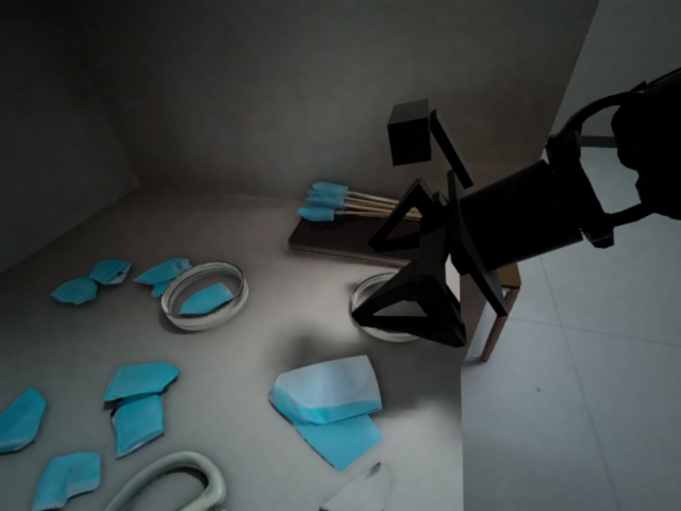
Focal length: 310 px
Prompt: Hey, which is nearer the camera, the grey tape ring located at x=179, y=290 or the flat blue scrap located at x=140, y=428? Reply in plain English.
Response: The flat blue scrap is the nearer one.

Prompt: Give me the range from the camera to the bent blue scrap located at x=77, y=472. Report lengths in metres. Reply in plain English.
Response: It's about 0.207m away.

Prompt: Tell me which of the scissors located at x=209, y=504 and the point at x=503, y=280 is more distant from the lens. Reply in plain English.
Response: The point at x=503, y=280 sits farther back.

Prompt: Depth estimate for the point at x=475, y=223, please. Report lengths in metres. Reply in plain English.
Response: 0.198m.

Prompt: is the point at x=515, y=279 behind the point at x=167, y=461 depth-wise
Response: Yep

